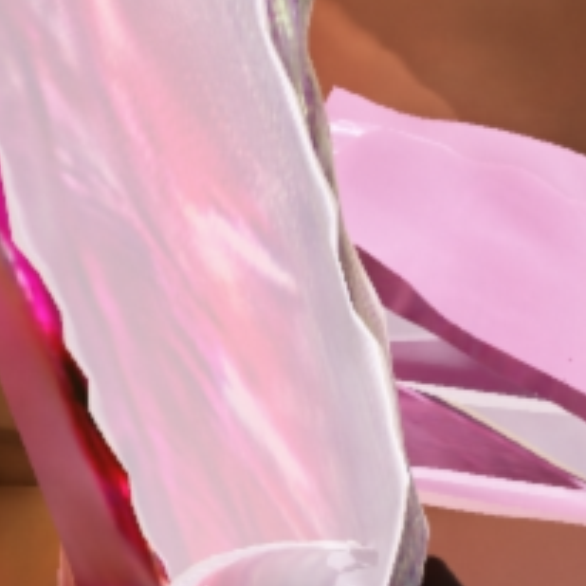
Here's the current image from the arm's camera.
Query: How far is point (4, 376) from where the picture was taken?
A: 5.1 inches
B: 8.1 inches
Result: A
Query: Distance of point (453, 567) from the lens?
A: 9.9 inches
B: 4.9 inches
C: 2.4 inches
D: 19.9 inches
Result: A
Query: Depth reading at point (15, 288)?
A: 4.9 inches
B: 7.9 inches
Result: A
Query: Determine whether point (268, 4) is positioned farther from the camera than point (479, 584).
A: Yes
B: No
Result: B
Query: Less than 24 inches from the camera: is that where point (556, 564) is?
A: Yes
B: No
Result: A
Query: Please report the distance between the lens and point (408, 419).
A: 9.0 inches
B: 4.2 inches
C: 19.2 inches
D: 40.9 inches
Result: A
